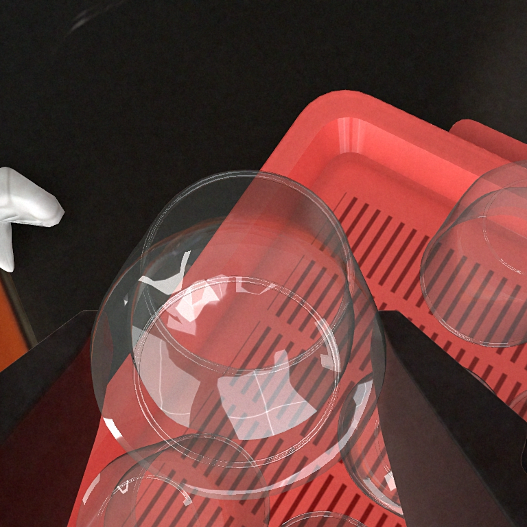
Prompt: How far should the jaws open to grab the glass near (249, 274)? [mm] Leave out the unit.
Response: 45

